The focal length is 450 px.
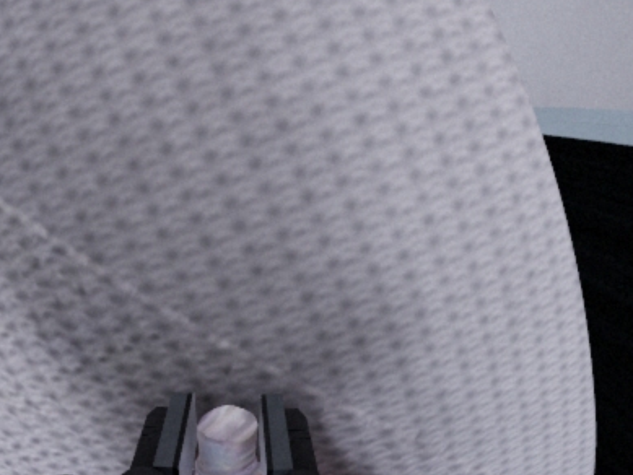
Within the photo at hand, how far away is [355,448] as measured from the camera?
169 millimetres

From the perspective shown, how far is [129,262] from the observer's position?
0.442 feet

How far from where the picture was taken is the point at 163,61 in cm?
12.0

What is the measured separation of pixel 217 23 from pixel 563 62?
3.421 ft

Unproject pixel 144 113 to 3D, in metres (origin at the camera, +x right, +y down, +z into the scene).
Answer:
(-0.051, -0.037, 0.124)

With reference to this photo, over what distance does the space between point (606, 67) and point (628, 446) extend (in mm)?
944

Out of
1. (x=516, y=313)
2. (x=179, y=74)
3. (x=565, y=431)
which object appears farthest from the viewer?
(x=565, y=431)

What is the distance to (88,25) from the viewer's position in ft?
0.371

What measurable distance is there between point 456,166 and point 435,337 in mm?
62

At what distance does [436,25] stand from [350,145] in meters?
0.049

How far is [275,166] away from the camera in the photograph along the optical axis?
0.135 meters

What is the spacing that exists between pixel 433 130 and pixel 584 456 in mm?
203

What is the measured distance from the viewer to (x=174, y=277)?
13.9 cm

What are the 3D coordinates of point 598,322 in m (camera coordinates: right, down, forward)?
(0.320, 0.099, 0.439)

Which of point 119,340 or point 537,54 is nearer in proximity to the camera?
point 119,340

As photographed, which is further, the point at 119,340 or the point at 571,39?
the point at 571,39

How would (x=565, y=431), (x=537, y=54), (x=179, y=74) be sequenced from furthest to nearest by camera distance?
(x=537, y=54) → (x=565, y=431) → (x=179, y=74)

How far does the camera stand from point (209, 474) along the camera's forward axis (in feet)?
0.404

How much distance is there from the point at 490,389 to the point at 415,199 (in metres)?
0.090

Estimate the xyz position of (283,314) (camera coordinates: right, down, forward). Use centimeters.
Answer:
(-1.0, 2.6, 14.8)

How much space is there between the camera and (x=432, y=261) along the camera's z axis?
152 mm

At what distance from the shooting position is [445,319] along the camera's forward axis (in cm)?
15.9

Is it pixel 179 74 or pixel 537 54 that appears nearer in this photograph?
pixel 179 74
